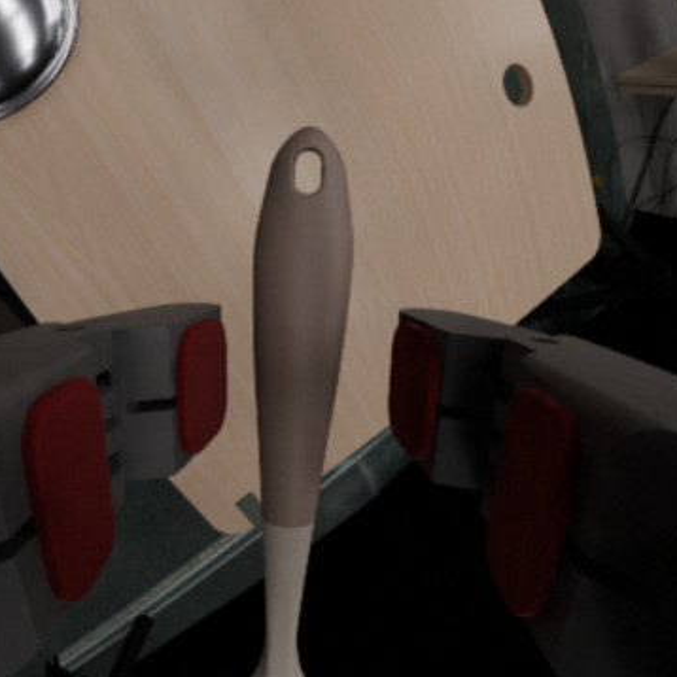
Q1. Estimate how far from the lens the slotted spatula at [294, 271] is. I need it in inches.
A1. Approximately 5.2 inches.

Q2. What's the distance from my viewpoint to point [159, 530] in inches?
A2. Approximately 47.3 inches.

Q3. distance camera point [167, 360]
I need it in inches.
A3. Approximately 4.1 inches.

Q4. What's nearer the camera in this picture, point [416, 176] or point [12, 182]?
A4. Point [12, 182].

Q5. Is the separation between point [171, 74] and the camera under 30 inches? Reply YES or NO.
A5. YES.

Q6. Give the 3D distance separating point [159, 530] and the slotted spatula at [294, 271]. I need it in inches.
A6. Approximately 49.8 inches.

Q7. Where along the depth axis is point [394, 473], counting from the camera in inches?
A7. Approximately 60.6 inches.

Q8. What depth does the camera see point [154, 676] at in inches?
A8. Approximately 48.4 inches.

